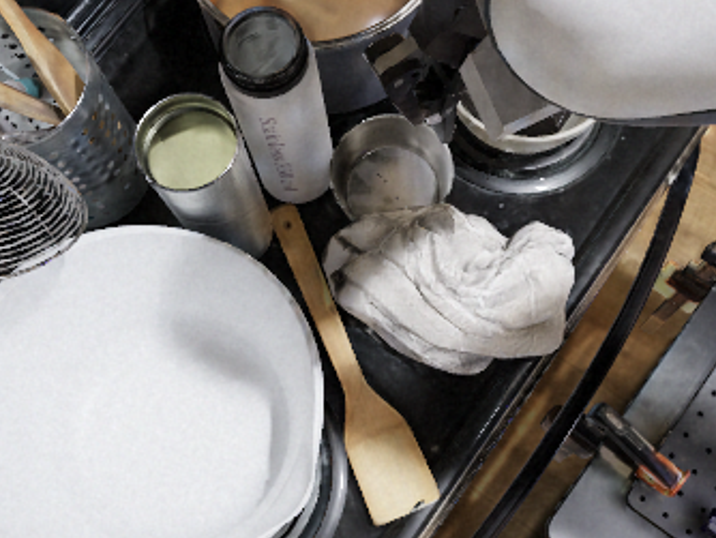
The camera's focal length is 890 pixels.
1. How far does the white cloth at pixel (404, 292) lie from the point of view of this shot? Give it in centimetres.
The white cloth at pixel (404, 292) is at a depth of 72.5 cm.
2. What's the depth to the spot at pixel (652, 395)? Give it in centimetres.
The spot at pixel (652, 395) has a depth from the camera of 87.8 cm.
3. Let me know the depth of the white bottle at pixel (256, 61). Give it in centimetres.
The camera is separated from the white bottle at pixel (256, 61) by 71.4 cm.
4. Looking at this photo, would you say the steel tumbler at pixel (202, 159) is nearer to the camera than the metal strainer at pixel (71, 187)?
No
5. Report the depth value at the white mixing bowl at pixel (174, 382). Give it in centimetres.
The white mixing bowl at pixel (174, 382) has a depth from the camera of 77.5 cm.
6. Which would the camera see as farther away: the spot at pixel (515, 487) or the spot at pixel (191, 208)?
Of the spot at pixel (515, 487) and the spot at pixel (191, 208), the more remote from the camera is the spot at pixel (515, 487).
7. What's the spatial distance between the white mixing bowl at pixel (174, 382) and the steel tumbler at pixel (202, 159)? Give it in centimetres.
In the real scene, the white mixing bowl at pixel (174, 382) and the steel tumbler at pixel (202, 159) are separated by 19.5 cm, point to point.
